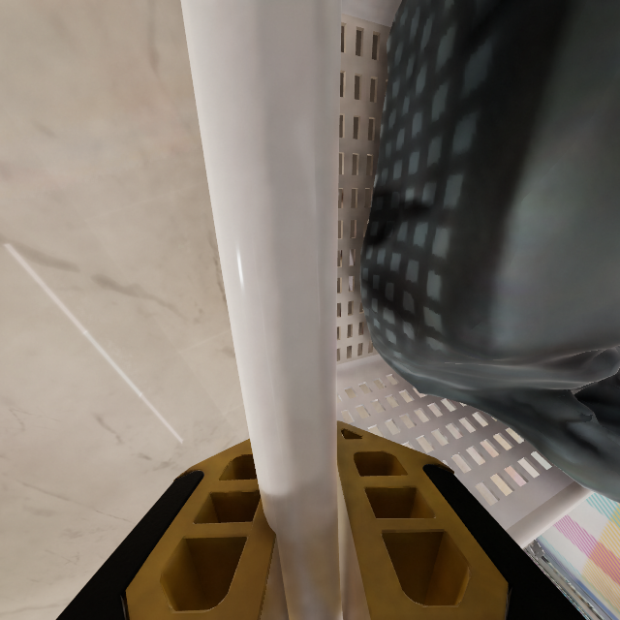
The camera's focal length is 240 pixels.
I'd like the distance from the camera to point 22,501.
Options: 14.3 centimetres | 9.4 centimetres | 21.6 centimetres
14.3 centimetres
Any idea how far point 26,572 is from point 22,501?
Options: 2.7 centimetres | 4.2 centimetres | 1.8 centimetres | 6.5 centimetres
6.5 centimetres
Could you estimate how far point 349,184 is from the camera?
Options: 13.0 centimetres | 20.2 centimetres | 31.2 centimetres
13.0 centimetres
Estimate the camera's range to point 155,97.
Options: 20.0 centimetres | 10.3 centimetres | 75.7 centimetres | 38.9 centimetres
10.3 centimetres
